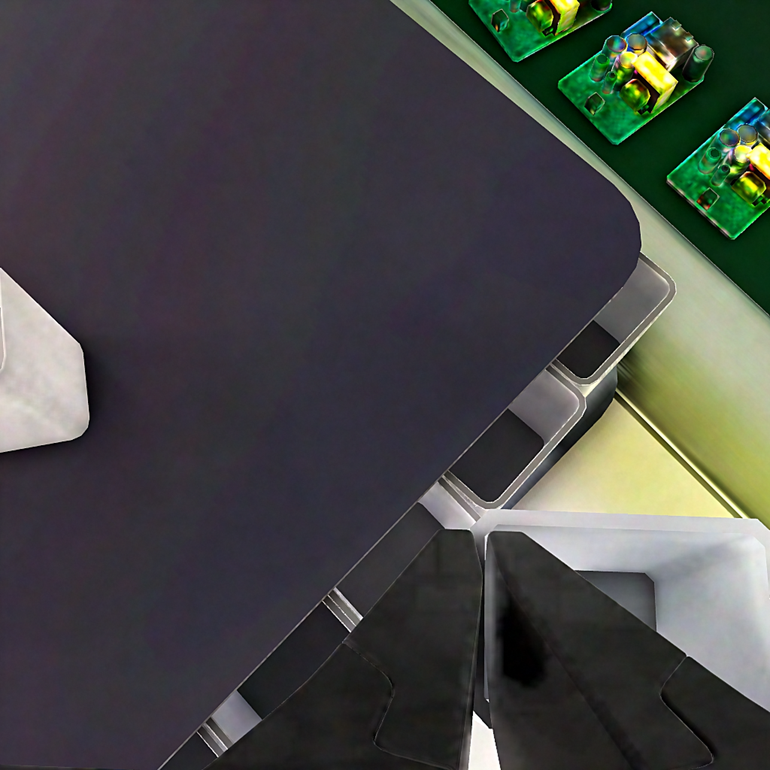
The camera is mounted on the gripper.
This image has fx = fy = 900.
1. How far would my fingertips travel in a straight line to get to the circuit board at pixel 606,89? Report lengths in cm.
About 23.9 cm
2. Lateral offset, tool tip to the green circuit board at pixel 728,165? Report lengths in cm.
Right: 9.6 cm
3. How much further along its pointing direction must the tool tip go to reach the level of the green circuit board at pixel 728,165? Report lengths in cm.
About 20.4 cm
